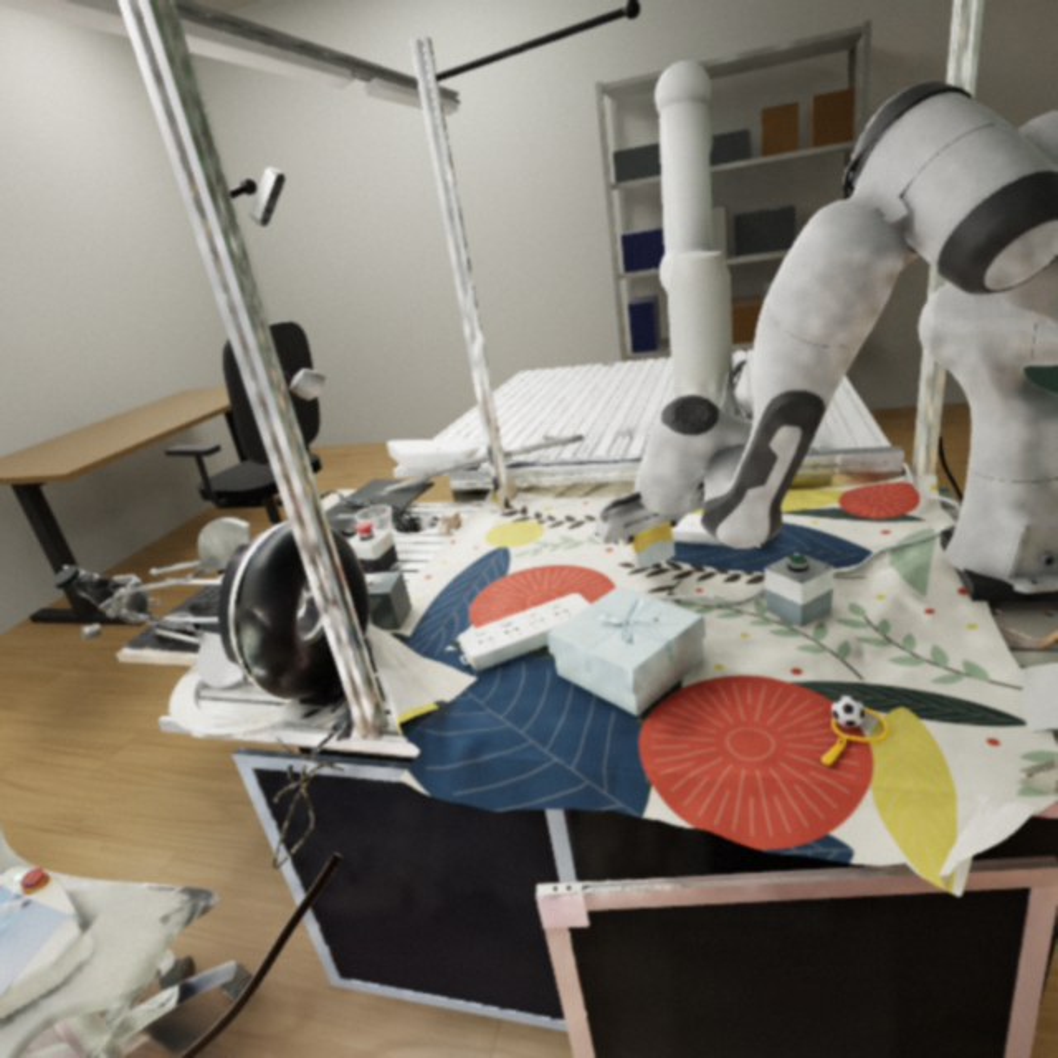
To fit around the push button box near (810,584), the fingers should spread 9.1 cm.
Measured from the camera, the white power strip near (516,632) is 101.2 cm away.
